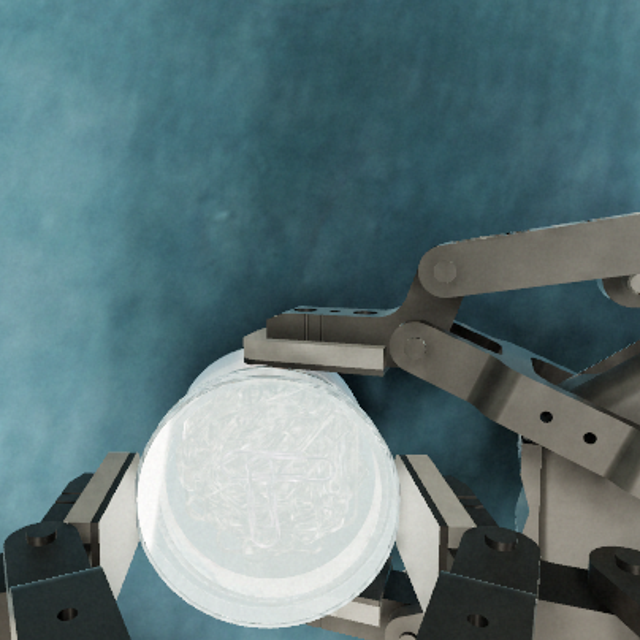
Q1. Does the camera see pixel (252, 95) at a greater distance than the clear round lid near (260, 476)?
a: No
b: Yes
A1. b

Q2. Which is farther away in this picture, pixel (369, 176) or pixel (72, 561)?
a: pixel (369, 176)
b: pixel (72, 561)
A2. a

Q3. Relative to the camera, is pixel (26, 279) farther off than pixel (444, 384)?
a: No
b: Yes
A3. b

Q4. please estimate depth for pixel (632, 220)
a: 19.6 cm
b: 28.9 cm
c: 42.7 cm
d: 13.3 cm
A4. d

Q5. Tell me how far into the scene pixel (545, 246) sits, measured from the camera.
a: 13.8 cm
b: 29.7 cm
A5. a

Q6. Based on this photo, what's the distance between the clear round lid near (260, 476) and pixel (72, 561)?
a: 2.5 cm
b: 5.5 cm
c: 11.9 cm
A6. b

